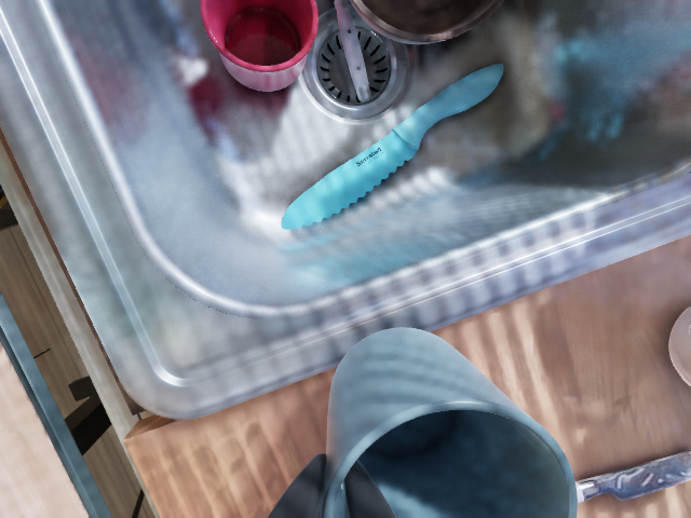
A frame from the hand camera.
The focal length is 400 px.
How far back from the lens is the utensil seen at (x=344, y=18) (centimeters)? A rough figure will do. 40 centimetres
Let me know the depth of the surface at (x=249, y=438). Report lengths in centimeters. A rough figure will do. 26 centimetres
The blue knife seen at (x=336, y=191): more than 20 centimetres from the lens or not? yep
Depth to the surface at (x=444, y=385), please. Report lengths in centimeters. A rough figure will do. 14 centimetres
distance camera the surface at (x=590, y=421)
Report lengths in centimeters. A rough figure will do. 28 centimetres
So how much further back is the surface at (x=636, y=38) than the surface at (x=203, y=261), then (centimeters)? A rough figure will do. 5 centimetres
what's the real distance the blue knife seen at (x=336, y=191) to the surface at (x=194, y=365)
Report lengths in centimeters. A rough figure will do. 23 centimetres
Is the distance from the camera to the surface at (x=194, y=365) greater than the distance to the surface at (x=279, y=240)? nope
